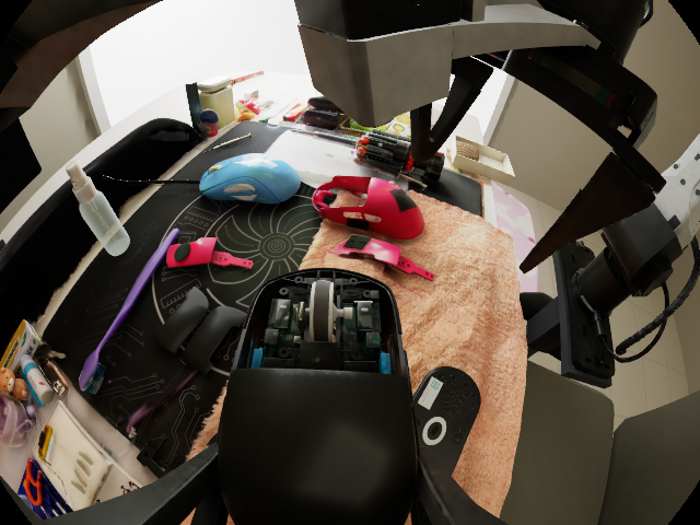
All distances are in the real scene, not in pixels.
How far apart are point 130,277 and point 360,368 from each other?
25.2 cm

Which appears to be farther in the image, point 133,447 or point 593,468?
point 593,468

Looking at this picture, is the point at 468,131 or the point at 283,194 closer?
the point at 283,194

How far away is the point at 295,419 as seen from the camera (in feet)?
0.208

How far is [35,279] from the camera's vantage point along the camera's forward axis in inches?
6.92

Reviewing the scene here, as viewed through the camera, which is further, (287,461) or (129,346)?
(129,346)

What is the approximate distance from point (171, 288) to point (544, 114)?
1.890 metres

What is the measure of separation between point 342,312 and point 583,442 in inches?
24.48

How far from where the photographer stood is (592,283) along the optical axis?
9.10 inches

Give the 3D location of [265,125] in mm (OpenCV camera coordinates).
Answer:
(-136, -221, 407)

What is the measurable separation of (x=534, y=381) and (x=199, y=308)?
0.553 metres

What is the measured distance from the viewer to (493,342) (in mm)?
225

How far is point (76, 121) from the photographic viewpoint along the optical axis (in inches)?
18.50

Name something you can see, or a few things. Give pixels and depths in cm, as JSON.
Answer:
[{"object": "black mouse", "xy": [333, 399], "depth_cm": 6.8}, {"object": "open white box", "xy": [494, 161], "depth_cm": 43.1}, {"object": "pink button cover", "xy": [183, 252], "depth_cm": 22.9}, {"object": "blue mouse", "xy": [286, 181], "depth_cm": 28.4}]

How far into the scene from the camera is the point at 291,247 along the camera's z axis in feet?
0.856

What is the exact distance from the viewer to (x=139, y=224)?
0.843 ft

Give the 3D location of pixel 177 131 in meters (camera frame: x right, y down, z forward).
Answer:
(-0.258, -0.195, 0.339)

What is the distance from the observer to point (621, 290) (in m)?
0.198
